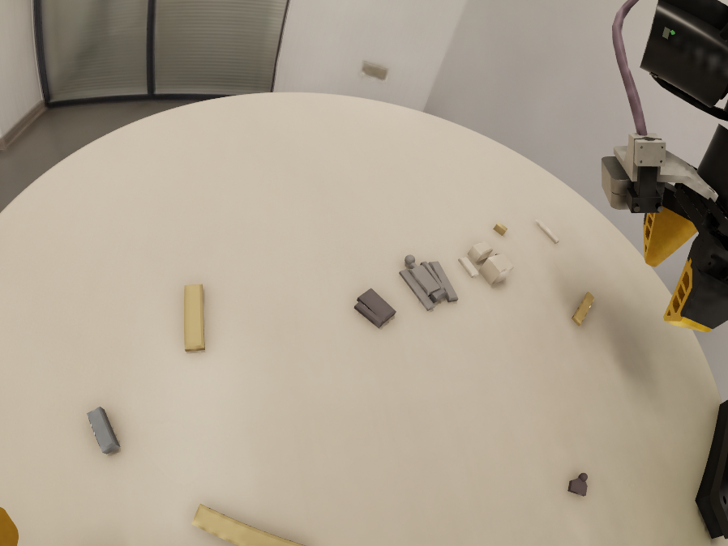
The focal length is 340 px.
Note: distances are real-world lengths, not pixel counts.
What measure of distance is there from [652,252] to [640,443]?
0.543 feet

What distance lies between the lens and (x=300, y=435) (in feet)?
0.474

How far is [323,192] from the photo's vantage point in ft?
0.861

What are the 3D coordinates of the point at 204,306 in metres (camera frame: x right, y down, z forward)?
(-0.089, 0.019, 0.173)

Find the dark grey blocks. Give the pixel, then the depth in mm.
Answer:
[376,316], 195 mm

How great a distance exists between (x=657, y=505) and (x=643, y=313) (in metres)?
0.221

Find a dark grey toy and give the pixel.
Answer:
(424, 281)

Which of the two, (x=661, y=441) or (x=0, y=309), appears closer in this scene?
(x=0, y=309)

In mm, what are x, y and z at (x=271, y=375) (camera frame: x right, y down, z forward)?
(-47, 52, 160)

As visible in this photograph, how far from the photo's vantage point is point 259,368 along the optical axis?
0.161 metres

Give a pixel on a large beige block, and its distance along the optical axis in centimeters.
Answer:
(494, 264), 23.5 centimeters

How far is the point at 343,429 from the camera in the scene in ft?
0.497

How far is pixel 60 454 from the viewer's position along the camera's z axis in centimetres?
9.6

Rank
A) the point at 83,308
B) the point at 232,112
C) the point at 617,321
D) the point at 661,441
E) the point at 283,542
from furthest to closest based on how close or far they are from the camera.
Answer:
the point at 232,112
the point at 617,321
the point at 661,441
the point at 83,308
the point at 283,542

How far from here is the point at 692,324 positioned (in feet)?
0.485

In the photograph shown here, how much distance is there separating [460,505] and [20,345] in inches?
10.09

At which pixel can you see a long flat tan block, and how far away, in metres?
[266,541], 0.105 metres

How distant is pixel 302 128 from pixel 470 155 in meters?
0.209

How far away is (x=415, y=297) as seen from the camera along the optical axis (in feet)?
0.714

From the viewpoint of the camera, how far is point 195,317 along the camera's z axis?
0.534 ft

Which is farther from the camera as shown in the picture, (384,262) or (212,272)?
(384,262)
